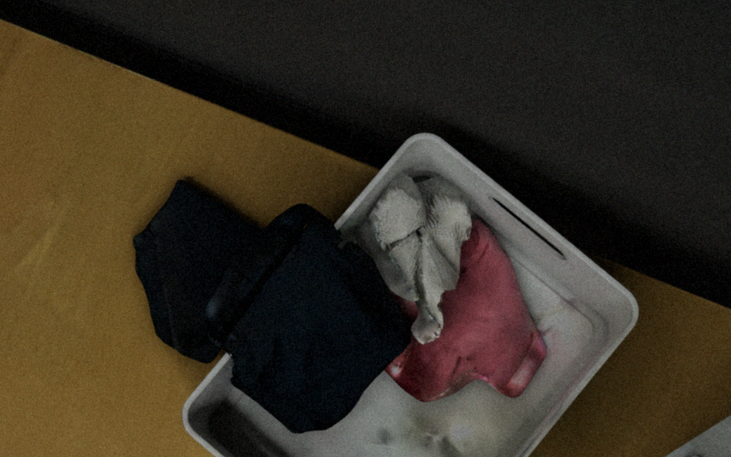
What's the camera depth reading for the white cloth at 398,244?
Roughly 7.3 ft from the viewpoint.
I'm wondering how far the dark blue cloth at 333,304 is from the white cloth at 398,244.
My estimate is 0.4 ft.
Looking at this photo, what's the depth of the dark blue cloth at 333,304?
7.0 ft or so.
